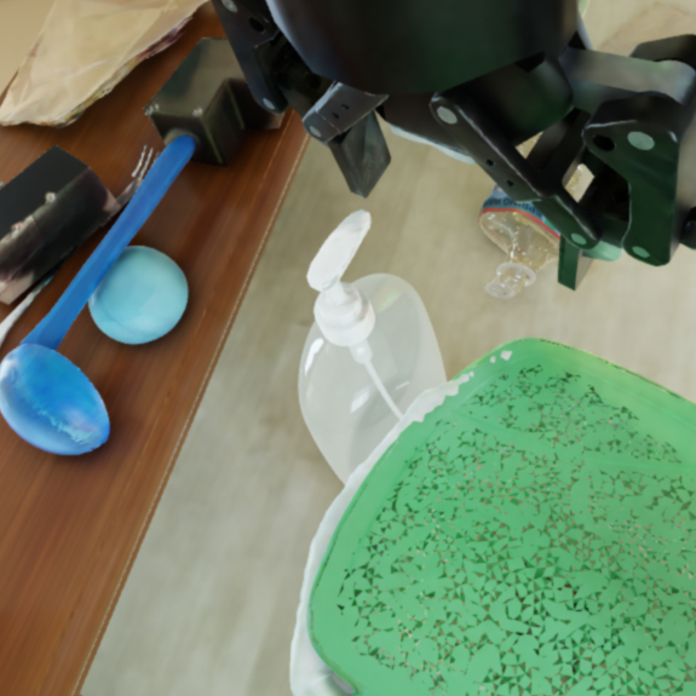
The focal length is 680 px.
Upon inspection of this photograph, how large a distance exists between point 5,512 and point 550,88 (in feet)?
1.247

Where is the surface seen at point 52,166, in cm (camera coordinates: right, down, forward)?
(-20.0, -12.3, 46.4)

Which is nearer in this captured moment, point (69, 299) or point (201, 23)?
point (69, 299)

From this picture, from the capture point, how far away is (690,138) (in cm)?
14.9

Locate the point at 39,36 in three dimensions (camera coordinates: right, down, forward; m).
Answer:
(-0.274, -0.277, 0.607)

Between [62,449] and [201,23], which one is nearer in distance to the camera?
[62,449]

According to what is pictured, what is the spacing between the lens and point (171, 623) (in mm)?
516

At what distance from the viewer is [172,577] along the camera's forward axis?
531mm

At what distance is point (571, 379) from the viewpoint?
1.014ft

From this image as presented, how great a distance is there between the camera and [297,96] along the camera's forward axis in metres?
0.239

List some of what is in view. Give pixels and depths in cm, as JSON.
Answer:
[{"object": "blue long handled utensil", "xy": [76, 409], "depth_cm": 38.3}, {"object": "brown paper bag", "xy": [56, 87], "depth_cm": 55.1}, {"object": "soap dispenser bottle", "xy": [357, 398], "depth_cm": 35.8}]

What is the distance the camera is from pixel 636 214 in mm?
174

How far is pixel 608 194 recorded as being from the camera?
19.7cm

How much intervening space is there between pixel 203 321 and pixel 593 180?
29.0 centimetres

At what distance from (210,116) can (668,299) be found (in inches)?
15.07

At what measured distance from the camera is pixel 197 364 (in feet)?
1.408

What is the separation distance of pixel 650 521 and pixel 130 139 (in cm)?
45.1

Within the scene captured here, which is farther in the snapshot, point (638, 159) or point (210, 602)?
point (210, 602)
